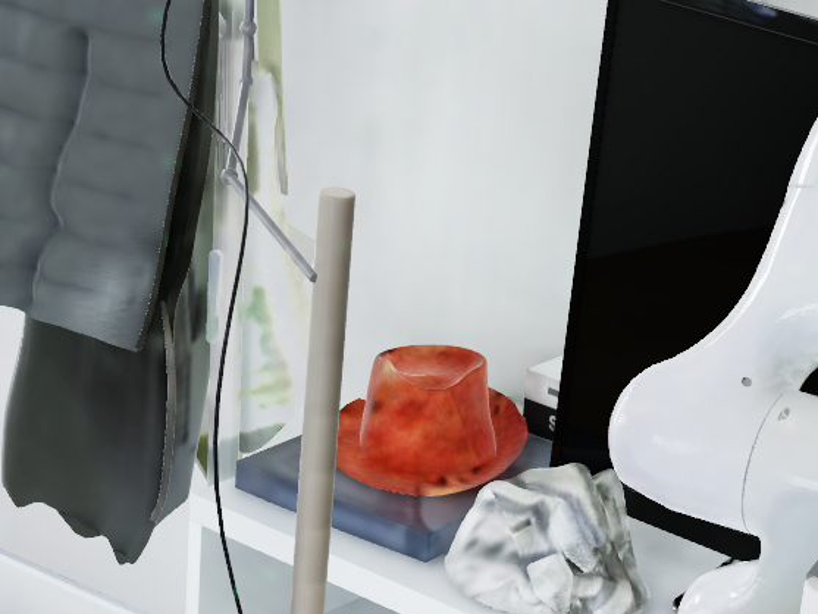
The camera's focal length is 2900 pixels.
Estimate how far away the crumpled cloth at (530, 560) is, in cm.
305.8
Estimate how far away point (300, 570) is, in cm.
230.4
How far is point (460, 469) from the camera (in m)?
3.228
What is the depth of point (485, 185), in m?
3.446
